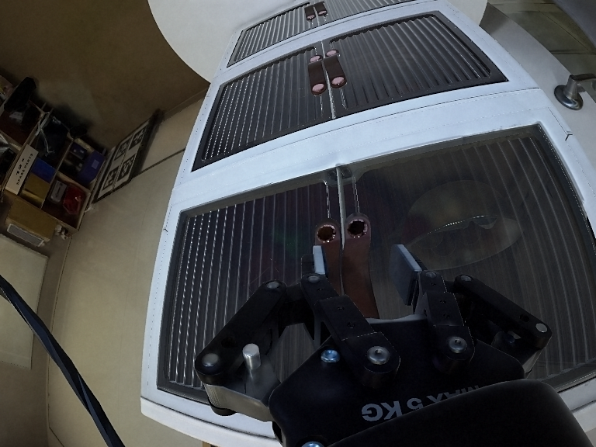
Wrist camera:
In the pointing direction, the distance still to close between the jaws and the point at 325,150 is 10.1 centimetres.
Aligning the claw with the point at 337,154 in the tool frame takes 0.1 centimetres left and 5.9 centimetres up.
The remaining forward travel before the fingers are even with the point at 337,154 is 9.1 centimetres.
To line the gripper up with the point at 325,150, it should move 1.2 centimetres left and 6.2 centimetres up.
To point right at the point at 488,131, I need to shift 12.3 centimetres right and 9.2 centimetres up.
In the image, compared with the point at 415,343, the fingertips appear higher.
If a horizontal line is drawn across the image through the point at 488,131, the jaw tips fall below it.
